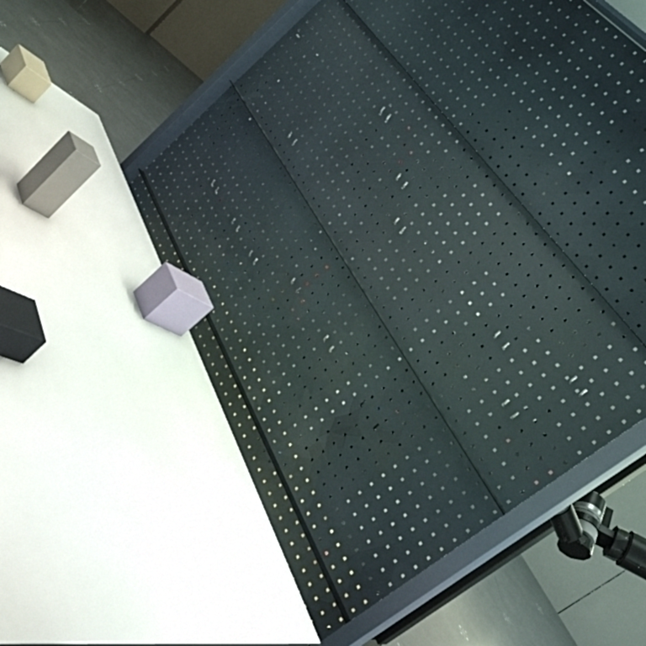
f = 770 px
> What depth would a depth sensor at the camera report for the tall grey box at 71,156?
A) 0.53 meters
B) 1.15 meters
B) 1.15 meters
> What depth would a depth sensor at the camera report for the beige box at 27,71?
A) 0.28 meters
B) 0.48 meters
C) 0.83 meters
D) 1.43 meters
D) 1.43 meters
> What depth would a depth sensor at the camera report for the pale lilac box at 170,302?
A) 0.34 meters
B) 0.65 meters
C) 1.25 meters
C) 1.25 meters
